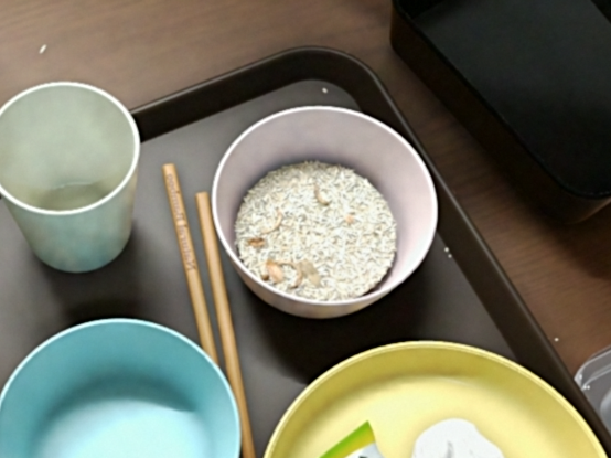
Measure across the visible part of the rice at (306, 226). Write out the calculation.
Real size ≈ 8.8 cm
Edge pixels: (242, 204), (392, 257)
Size in the image = √((392 − 242)² + (257 − 204)²) = 159 px
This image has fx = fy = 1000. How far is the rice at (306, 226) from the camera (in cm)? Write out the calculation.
Depth = focal length × real size ÷ size in the image = 1000 × 8.8 ÷ 159 = 55.3 cm
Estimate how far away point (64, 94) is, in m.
0.509
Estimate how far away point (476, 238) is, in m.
0.560
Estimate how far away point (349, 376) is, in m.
0.527
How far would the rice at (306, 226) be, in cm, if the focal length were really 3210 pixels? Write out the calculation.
Depth = focal length × real size ÷ size in the image = 3210 × 8.8 ÷ 159 = 177.7 cm
